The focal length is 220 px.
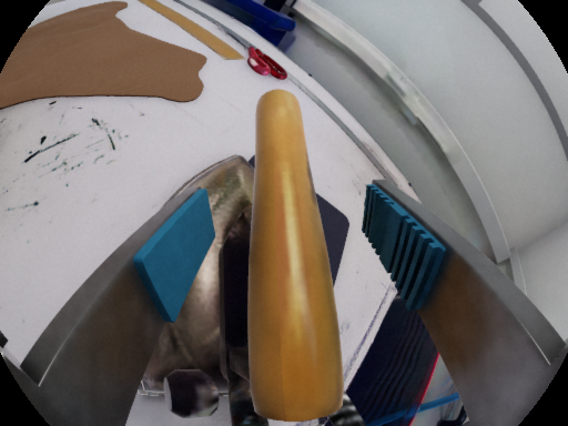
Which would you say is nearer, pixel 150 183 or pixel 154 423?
pixel 154 423

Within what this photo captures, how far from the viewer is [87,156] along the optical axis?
0.461ft

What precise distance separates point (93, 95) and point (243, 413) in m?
0.33

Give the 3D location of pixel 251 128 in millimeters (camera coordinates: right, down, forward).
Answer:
(-42, -110, 265)

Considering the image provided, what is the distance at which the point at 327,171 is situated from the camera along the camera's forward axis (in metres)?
0.30

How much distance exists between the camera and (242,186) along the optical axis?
162 mm

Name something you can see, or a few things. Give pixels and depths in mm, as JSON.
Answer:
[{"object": "red handled scissors", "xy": [266, 68], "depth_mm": 351}, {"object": "blue hose", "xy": [427, 406], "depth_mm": 163}, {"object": "long tan strip", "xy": [215, 41], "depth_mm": 349}]

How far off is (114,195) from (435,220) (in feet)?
0.68

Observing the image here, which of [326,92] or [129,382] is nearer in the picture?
[129,382]

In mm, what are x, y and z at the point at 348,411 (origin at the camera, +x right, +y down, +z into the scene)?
(28, 84, 63)

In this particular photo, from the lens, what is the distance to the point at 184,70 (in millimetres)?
253

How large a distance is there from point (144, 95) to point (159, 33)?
246 millimetres

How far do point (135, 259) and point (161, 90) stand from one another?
0.885 feet

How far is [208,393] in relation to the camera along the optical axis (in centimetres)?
6.7

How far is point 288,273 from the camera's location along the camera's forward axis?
6.3 cm

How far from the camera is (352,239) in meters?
0.26

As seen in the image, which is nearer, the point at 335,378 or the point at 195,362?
the point at 335,378

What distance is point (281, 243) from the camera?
6.9 cm
